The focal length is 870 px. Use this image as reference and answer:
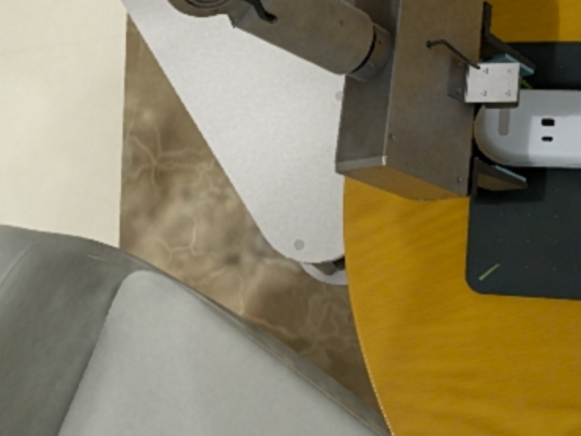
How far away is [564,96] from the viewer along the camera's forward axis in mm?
641

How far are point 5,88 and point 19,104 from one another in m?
0.051

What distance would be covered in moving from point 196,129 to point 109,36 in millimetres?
280

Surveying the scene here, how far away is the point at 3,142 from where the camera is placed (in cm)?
170.1

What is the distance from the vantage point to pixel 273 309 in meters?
1.477

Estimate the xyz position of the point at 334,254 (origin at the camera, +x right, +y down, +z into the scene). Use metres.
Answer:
(0.053, 0.043, 1.042)

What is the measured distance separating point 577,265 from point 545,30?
0.627 ft

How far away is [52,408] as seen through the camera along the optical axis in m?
1.045

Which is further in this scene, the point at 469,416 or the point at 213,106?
the point at 213,106

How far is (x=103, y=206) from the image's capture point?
63.37 inches

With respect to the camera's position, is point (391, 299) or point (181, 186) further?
point (181, 186)

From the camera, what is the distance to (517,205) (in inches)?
25.79

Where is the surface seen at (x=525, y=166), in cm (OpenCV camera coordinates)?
(17.7, -3.9, 64.9)

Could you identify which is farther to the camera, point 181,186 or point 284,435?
point 181,186

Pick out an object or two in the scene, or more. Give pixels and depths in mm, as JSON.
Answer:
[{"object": "white computer mouse", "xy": [561, 133], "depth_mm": 634}]

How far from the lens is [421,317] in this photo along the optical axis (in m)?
0.657

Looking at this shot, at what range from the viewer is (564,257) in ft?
2.089

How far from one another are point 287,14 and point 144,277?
23.53 inches
